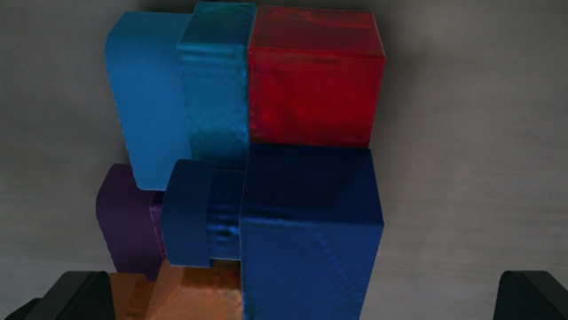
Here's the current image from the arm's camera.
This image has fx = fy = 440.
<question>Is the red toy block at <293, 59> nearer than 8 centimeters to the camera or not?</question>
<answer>No.</answer>
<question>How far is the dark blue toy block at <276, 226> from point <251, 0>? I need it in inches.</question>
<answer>2.9 inches.</answer>
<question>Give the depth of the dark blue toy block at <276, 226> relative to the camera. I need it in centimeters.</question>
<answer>11.4 centimeters.</answer>
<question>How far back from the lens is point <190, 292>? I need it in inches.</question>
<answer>5.3 inches.</answer>
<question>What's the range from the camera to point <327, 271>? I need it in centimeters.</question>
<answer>12.6 centimeters.</answer>
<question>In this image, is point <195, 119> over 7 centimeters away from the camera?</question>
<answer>Yes.</answer>
